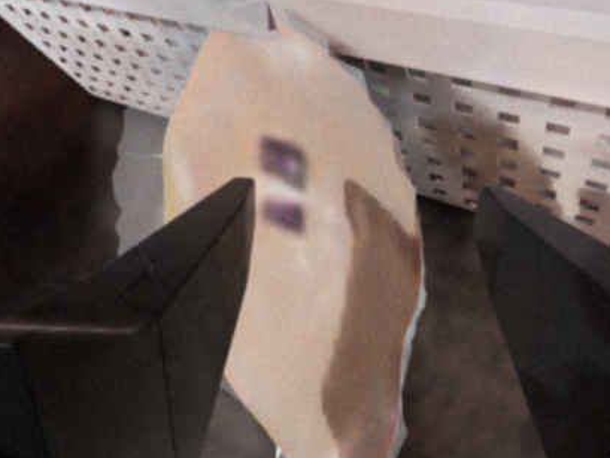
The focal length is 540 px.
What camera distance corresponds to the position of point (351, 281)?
151 millimetres

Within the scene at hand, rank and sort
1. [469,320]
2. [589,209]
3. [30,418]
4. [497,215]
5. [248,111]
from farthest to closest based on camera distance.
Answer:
[469,320] → [589,209] → [248,111] → [497,215] → [30,418]

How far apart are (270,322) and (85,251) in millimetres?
102

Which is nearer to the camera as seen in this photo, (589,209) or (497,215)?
(497,215)

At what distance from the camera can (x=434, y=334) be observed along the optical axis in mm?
186

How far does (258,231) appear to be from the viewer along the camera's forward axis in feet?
0.552

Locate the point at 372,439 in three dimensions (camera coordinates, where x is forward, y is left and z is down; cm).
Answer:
(14.9, -1.7, 5.3)

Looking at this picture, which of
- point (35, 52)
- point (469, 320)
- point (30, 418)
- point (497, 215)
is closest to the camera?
point (30, 418)

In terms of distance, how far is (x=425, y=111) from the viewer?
0.503 ft

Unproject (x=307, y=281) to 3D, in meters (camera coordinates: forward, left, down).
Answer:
(0.165, -0.001, 0.015)

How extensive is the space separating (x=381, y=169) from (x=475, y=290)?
94mm

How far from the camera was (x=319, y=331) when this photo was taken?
16.6 centimetres

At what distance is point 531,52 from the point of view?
0.287 ft

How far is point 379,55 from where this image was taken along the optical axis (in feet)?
0.343

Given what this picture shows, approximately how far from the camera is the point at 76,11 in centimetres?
20.0

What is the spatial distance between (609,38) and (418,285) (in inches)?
2.46

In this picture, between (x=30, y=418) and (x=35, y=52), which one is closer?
(x=30, y=418)

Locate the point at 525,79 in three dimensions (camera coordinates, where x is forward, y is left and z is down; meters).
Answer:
(0.092, -0.039, -0.026)

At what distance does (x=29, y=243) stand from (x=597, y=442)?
233mm

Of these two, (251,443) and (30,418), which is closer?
(30,418)

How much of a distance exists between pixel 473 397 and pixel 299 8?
12.8 cm

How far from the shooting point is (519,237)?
0.294 feet

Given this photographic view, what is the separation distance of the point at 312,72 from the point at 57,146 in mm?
208
